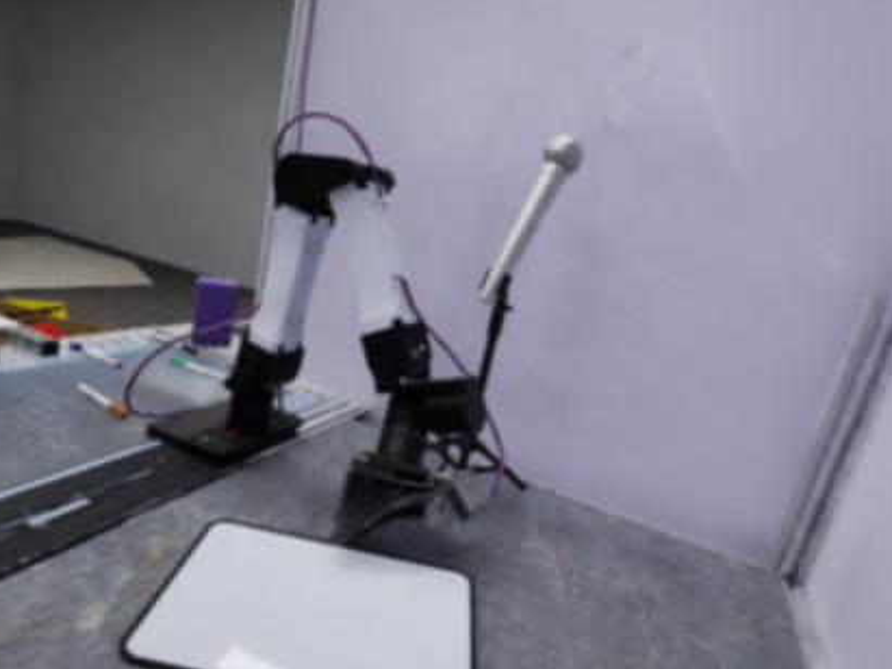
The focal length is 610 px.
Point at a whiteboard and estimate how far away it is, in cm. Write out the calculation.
Pixel: (333, 626)
Edges: (160, 587), (474, 657)
Size in the image = √((474 - 160)² + (657 - 587)²) = 322 px
Actual size ≈ 30.0 cm
Distance = focal length · actual size / size in the image = 610 · 30.0 / 322 = 56.8 cm
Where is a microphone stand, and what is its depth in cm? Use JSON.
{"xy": [569, 155], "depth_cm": 81.7}
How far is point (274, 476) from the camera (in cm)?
83.8
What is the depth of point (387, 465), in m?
0.69
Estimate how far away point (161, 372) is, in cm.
113.2
